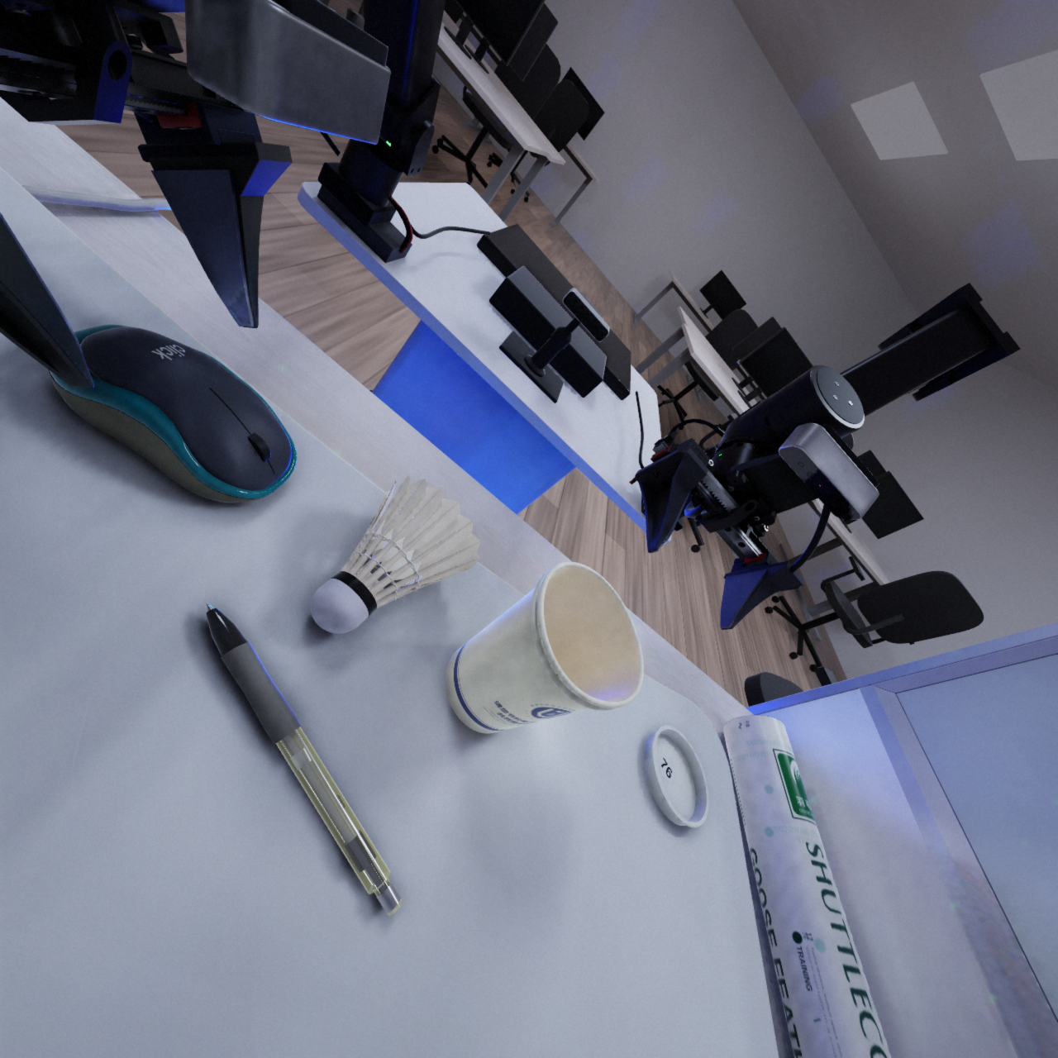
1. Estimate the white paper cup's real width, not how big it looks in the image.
About 2.4 inches.
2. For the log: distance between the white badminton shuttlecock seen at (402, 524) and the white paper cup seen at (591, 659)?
About 4.9 inches.
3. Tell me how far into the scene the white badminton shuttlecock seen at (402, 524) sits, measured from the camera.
About 8.7 inches.
